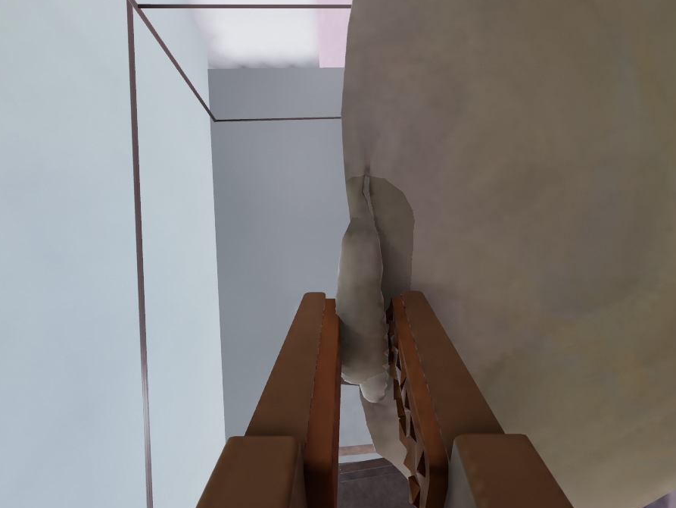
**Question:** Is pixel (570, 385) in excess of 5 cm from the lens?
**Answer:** yes

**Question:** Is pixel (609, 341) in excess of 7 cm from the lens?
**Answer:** yes

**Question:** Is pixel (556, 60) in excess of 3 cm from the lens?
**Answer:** yes

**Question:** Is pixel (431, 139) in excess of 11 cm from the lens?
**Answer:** no

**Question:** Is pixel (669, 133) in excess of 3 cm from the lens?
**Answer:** yes

